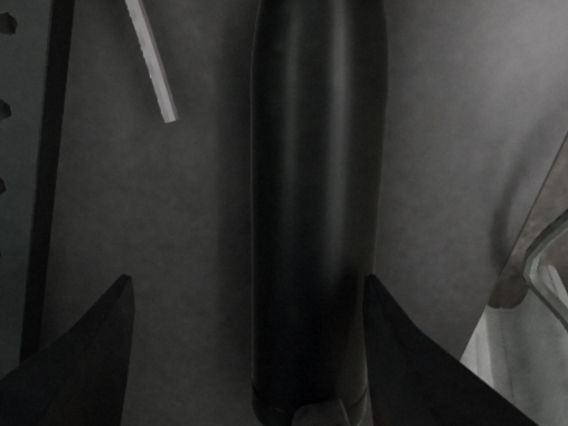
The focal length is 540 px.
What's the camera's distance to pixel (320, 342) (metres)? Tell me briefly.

Seen from the camera, pixel (320, 342) lies at a depth of 0.161 m.

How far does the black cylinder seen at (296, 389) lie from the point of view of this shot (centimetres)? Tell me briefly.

The black cylinder seen at (296, 389) has a depth from the camera of 16.7 cm.

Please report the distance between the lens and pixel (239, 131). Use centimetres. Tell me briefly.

Relative to the camera, pixel (239, 131) sits at a depth of 18.1 cm.

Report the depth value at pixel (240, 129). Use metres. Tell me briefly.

In camera coordinates, pixel (240, 129) has a depth of 0.180 m.

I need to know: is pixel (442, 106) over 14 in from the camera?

No.

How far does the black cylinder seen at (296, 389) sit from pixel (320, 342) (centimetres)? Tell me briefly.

The estimated distance from the black cylinder seen at (296, 389) to pixel (320, 342) is 1.9 cm.

